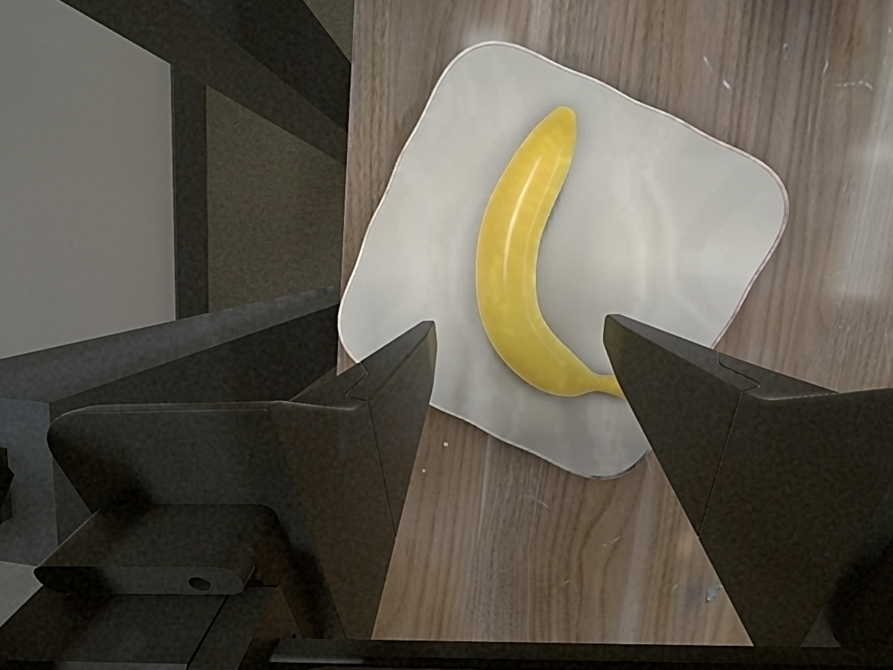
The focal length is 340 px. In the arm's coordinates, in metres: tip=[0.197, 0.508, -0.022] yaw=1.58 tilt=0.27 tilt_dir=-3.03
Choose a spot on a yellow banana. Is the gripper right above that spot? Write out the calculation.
Yellow banana: pixel (547, 162)
Spot straight below the gripper: (509, 302)
Error right in the image ≈ 0.022 m
Error up in the image ≈ 0.070 m
Image right, in the arm's axes = (cos(yaw), sin(yaw)) = (cos(1.58), sin(1.58)) = (-0.009, 1.000)
Image up, in the arm's axes = (-sin(yaw), cos(yaw)) = (-1.000, -0.009)
Move = error right · image right + error up · image up = 0.022 · (-0.009, 1.000) + 0.070 · (-1.000, -0.009) = (-0.070, 0.021) m
New position = tip + move = (0.197, 0.508) + (-0.070, 0.021) = (0.127, 0.529) m
Distance to move = √((-0.070)² + 0.021²) = 0.073 m
Lined up (within 0.02 m)? 0.073 ≥ 0.02, so no
